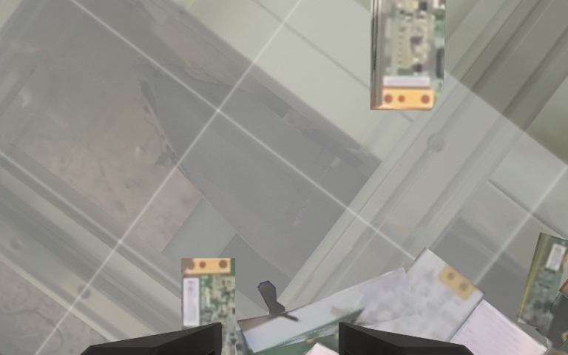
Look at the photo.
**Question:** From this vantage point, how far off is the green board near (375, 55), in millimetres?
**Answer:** 192 mm, roughly.

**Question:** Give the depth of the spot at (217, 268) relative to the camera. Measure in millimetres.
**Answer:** Looks like 203 mm.

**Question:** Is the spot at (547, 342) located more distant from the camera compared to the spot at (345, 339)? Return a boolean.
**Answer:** True

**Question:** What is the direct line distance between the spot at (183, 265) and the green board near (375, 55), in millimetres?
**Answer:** It comes to 176 mm.

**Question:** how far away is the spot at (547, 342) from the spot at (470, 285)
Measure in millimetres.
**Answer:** Around 62 mm.

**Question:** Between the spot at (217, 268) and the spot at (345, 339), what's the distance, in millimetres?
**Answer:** Best guess: 98 mm.

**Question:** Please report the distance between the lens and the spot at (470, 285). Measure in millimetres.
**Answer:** 202 mm.

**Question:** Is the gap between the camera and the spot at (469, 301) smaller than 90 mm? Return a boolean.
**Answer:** False

